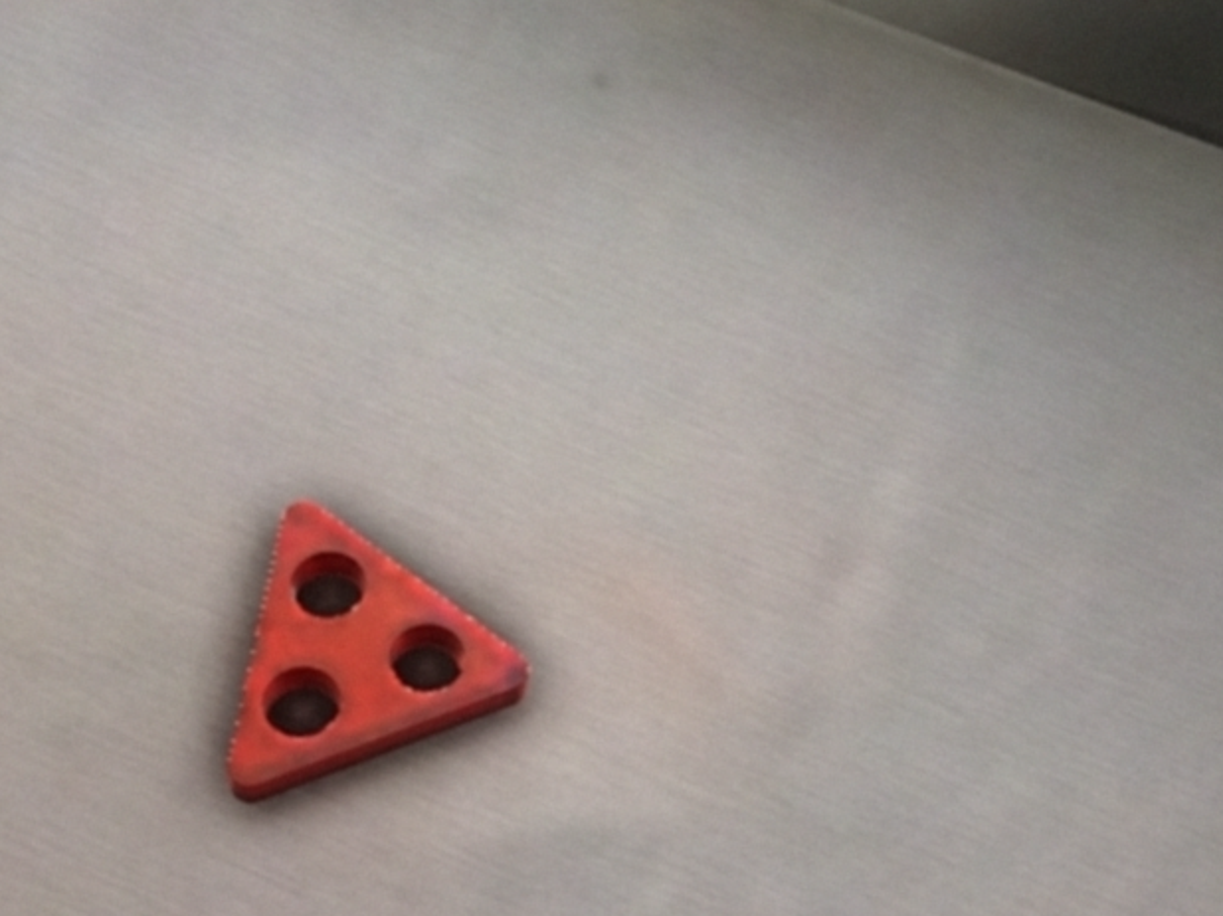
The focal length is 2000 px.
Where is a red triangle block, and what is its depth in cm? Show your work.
Position in the image: (495, 677)
Endpoints: (253, 647), (514, 705)
Apparent size = √((514 - 253)² + (705 - 647)²) = 267 px
Actual size ≈ 4.6 cm
Depth = focal length · actual size / apparent size = 2000 · 4.6 / 267 = 34.5 cm
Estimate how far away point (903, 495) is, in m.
0.396
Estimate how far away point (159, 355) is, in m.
0.379
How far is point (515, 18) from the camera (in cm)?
44.2
